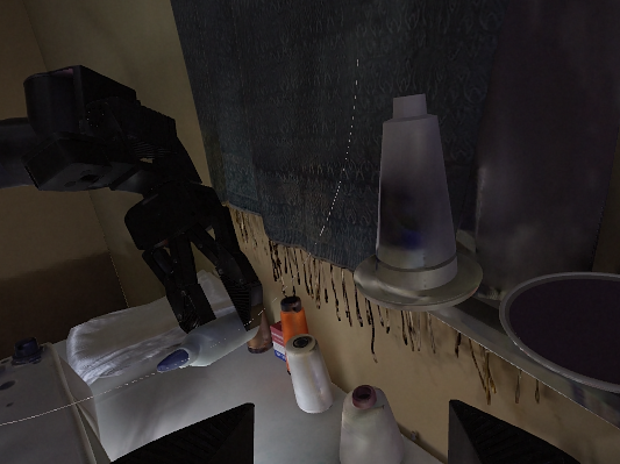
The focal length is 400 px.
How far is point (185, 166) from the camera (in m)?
0.48
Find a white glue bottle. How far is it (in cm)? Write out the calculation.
Pixel: (228, 328)
Opposite edges: (206, 323), (225, 355)
Size in the image = sqrt((225 - 206)^2 + (355 - 323)^2) = 37 px
Physical size: about 3.5 cm
Depth = focal length * physical size / size in the image = 400 * 3.5 / 37 = 37.8 cm
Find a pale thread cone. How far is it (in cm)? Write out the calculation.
Pixel: (412, 138)
Opposite edges: (416, 95), (416, 290)
Size in the image = 290 - 95 = 195 px
Physical size: about 13.1 cm
Depth = focal length * physical size / size in the image = 400 * 13.1 / 195 = 26.9 cm
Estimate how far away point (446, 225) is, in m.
0.27
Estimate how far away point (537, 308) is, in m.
0.24
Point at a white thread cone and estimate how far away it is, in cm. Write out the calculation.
Pixel: (308, 370)
Opposite edges: (300, 333), (320, 412)
Size in the image = sqrt((320 - 300)^2 + (412 - 333)^2) = 81 px
Physical size: about 11.2 cm
Depth = focal length * physical size / size in the image = 400 * 11.2 / 81 = 55.3 cm
